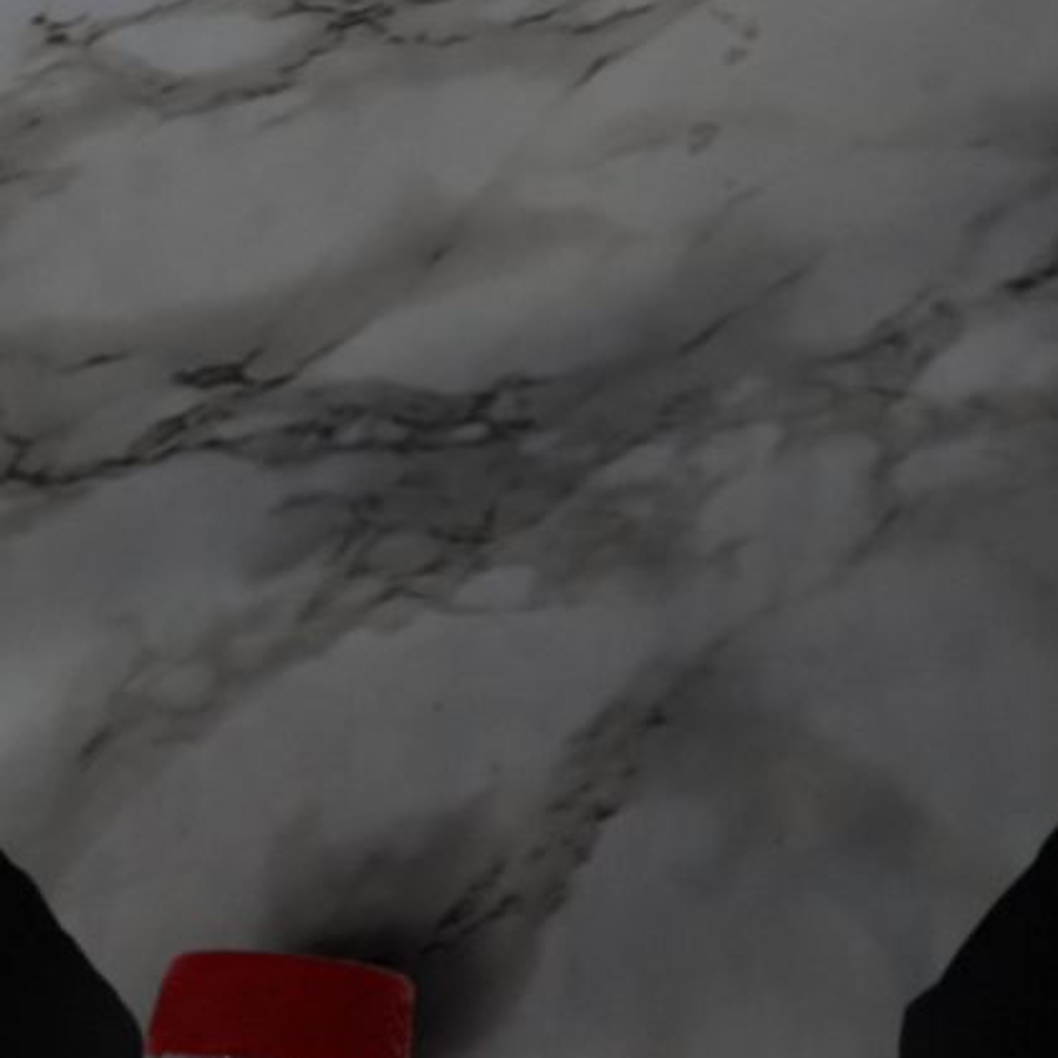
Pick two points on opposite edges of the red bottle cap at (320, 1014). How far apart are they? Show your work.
Physical size ≈ 3.1 cm
Opposite edges: (156, 999), (411, 1023)
Apparent size = √((411 - 156)² + (1023 - 999)²) = 256 px
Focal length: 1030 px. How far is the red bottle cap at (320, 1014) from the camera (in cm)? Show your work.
Distance = focal length × physical size / apparent size = 1030 × 3.1 / 256 = 12.5 cm
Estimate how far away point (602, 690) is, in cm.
15.7
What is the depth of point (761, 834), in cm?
14.4
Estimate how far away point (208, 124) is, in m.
0.226
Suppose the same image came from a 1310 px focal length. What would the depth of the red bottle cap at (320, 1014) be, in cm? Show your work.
Distance = focal length × physical size / apparent size = 1310 × 3.1 / 256 = 15.9 cm
